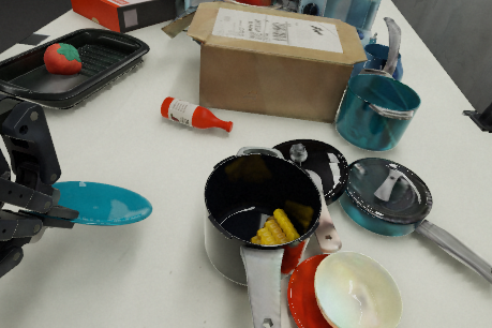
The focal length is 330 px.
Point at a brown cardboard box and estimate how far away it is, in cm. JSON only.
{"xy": [238, 47], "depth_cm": 47.9}
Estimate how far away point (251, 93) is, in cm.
52.9
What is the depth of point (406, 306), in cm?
33.8
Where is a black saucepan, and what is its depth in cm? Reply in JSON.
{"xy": [239, 197], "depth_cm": 38.8}
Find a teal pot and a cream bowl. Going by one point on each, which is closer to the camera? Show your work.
Teal pot: pixel (377, 123), depth ≈ 48.5 cm
Cream bowl: pixel (356, 293), depth ≈ 33.4 cm
Comparison: 33.4 < 48.5
Answer: cream bowl
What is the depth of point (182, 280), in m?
0.323
